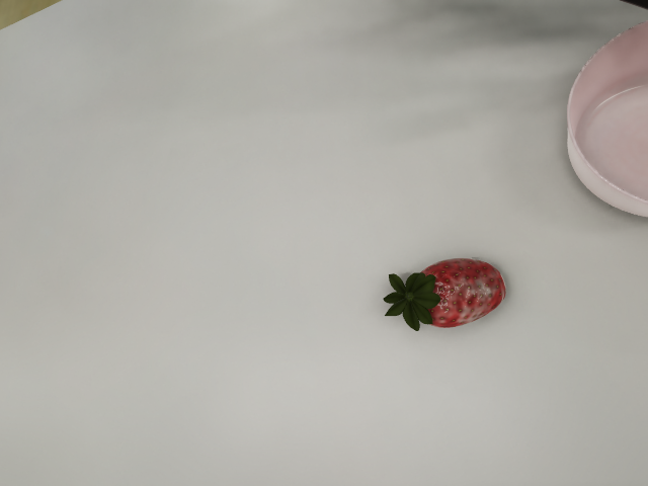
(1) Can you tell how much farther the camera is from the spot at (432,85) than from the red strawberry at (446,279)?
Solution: roughly 6.8 cm
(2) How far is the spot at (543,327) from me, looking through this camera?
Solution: roughly 22.2 cm
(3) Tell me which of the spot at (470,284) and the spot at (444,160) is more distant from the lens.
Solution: the spot at (444,160)
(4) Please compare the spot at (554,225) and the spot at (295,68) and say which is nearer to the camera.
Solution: the spot at (554,225)
